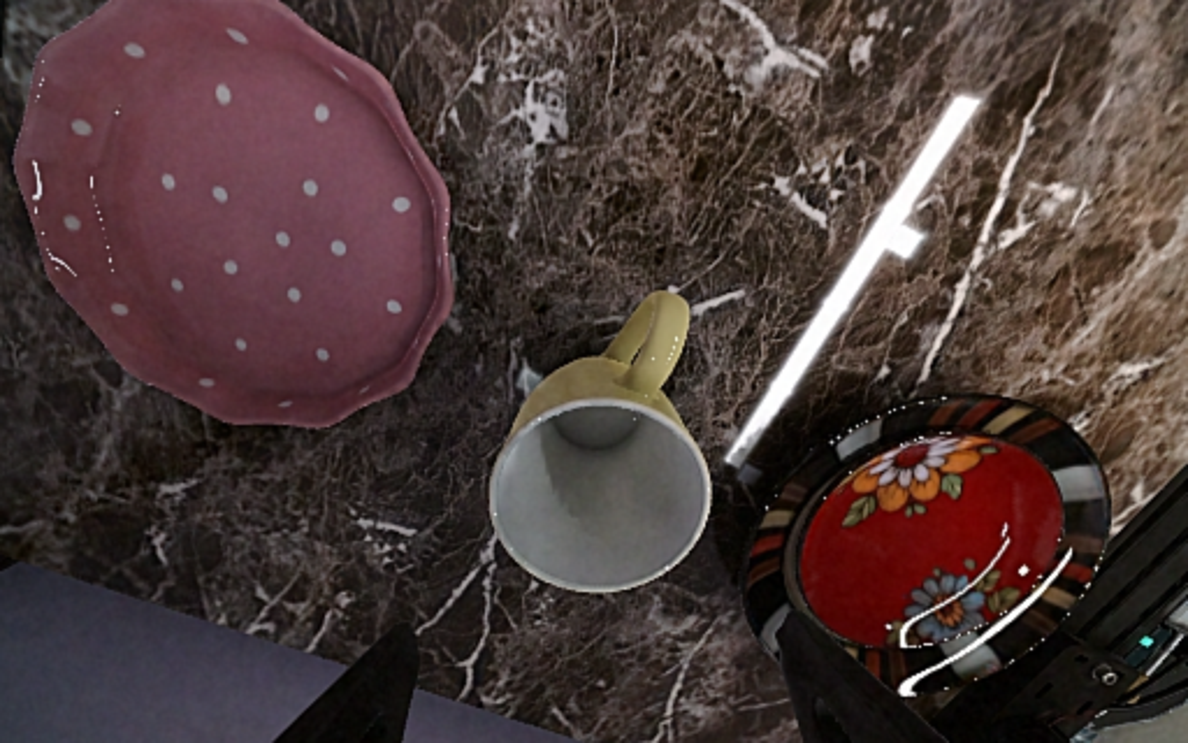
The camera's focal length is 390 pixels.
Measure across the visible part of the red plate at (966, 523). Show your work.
Actual size: about 16.0 cm
Opposite edges: (798, 590), (1057, 486)
Apparent size = sqrt((1057 - 798)^2 + (590 - 486)^2) = 279 px
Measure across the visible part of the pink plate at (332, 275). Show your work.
Actual size: about 19.4 cm
Opposite edges: (30, 213), (449, 213)
Apparent size = 449 - 30 = 419 px
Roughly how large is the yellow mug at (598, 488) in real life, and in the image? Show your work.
Actual size: about 9.5 cm
Opposite edges: (582, 357), (611, 591)
Apparent size = sqrt((611 - 582)^2 + (591 - 357)^2) = 236 px
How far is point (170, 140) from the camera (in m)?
0.190
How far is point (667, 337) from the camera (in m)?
0.133
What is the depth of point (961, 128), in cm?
20.2
